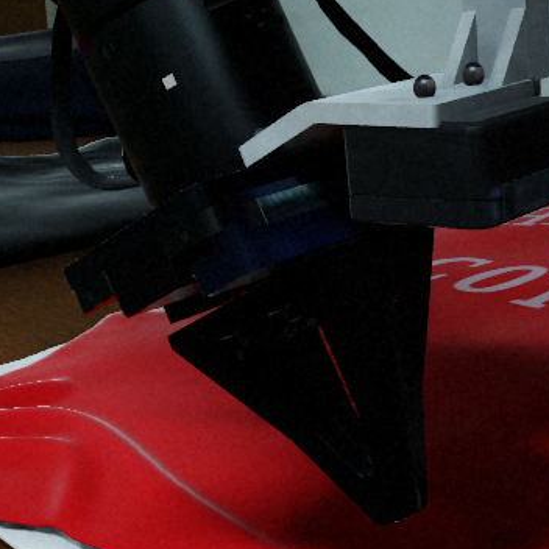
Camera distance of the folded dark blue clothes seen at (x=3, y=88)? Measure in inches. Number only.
51.2

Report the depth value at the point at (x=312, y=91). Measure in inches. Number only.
15.5

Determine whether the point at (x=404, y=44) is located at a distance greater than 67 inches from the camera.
No.

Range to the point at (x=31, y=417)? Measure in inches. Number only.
23.1

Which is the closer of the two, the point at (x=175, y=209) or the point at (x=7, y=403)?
point at (x=175, y=209)

